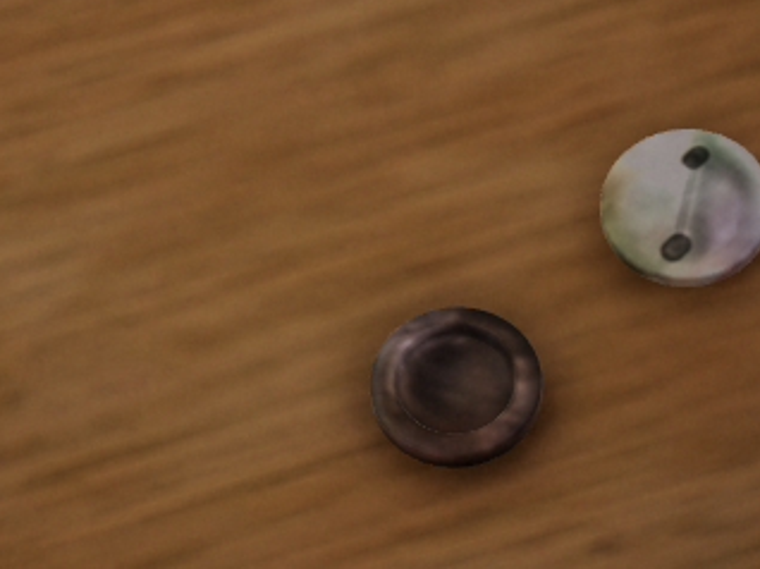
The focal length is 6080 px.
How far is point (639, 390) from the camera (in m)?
0.973
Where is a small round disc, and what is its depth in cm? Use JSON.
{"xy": [653, 199], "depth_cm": 98.4}
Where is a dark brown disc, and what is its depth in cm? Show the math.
Location: (448, 405)
Opposite edges: (371, 387), (542, 387)
Apparent size = 542 − 371 = 171 px
Physical size ≈ 2.7 cm
Depth = focal length × physical size ÷ apparent size = 6080 × 2.7 ÷ 171 = 96.0 cm
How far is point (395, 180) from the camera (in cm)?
99.6
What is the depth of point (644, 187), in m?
0.986
